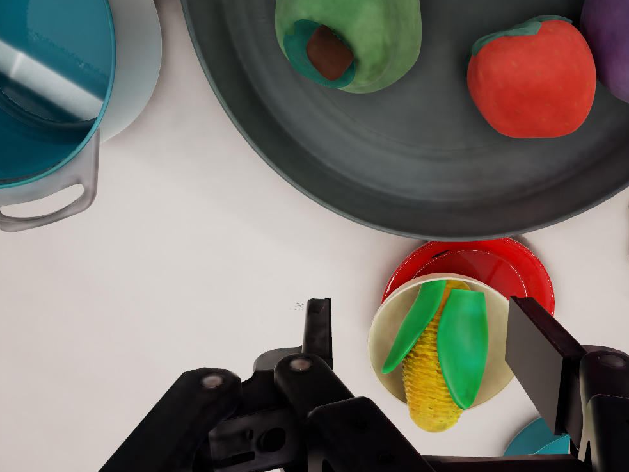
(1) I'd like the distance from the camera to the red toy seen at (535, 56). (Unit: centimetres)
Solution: Approximately 22.1 cm.
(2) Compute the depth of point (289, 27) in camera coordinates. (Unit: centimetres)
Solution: Approximately 20.0 cm.
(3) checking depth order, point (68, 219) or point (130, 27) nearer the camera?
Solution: Point (130, 27).
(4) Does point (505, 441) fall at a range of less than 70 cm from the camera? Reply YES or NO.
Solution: YES.
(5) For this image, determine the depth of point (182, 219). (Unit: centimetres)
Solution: Approximately 30.4 cm.
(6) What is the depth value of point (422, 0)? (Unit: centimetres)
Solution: Approximately 25.9 cm.
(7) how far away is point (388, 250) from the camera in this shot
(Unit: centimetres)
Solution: Approximately 30.8 cm.
